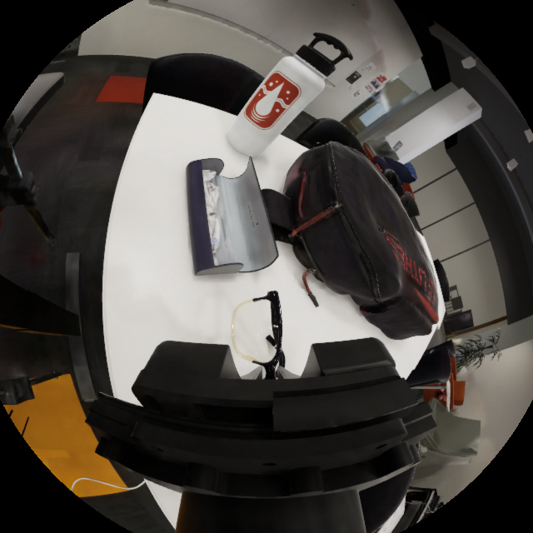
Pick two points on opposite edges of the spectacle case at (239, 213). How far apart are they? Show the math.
Actual span ≈ 9.9 cm
Edges: (188, 219), (267, 211)
Apparent span = √((267 − 188)² + (219 − 211)²) = 79 px
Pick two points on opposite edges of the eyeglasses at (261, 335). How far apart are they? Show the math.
Actual span ≈ 4.1 cm
Edges: (231, 338), (282, 334)
Apparent span = √((282 − 231)² + (338 − 334)²) = 51 px
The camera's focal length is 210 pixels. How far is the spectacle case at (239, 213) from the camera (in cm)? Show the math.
Depth = focal length × actual span ÷ apparent span = 210 × 9.9 ÷ 79 = 26.3 cm
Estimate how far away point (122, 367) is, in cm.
14.8
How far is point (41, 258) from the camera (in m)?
0.515
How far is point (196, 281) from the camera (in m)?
0.228
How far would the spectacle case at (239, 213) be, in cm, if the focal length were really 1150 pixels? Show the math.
Depth = focal length × actual span ÷ apparent span = 1150 × 9.9 ÷ 79 = 144.1 cm
